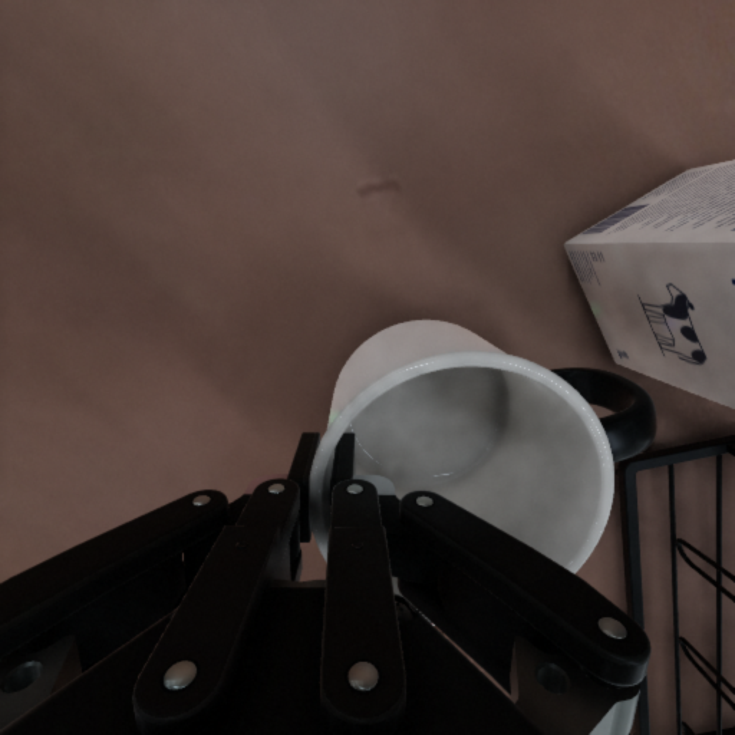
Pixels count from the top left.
Q: Please tell me the depth of the spot at (438, 342) as seen from the camera. I need it in inches.
A: about 5.9 inches
Q: Work out how far the black rack at (651, 460) is from the camera's viewpoint. I need it in inches.
A: about 9.6 inches
Q: How far is the spot at (92, 152) away from the black rack at (651, 460) (inches)?
A: about 12.8 inches
Q: whats closer to the camera the spot at (679, 696) or the spot at (27, 729)
A: the spot at (27, 729)
Q: Judging from the image, how far is the spot at (438, 342) from the spot at (679, 696) (inches)?
A: about 12.6 inches
Q: Camera-to-spot at (92, 152) range (inches)?
A: about 8.1 inches
